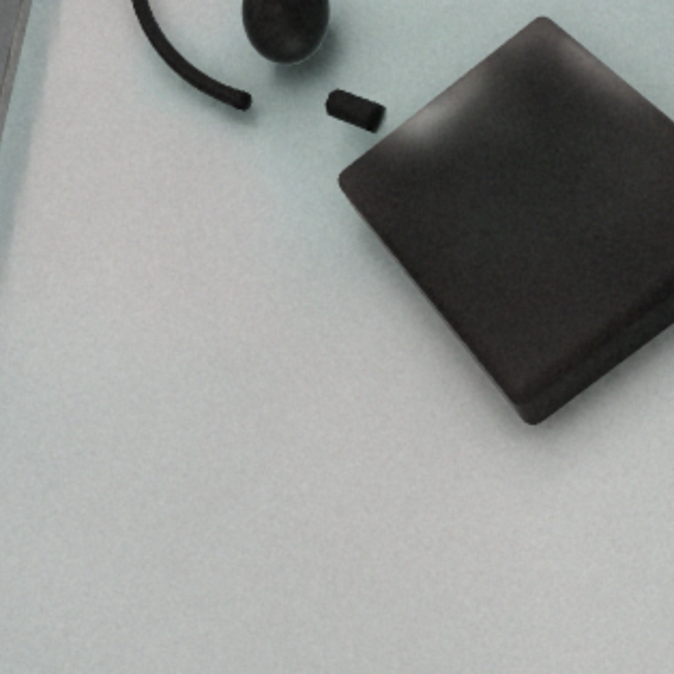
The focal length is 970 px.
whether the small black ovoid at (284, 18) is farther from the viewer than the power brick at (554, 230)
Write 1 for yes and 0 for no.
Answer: 1
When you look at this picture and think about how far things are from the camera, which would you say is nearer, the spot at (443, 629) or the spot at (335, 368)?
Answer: The spot at (443, 629).
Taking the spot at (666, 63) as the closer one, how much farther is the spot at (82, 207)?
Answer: 0.071 m.
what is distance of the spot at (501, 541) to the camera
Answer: 0.252 m.
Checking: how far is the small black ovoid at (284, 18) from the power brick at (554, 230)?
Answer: 0.128 m.
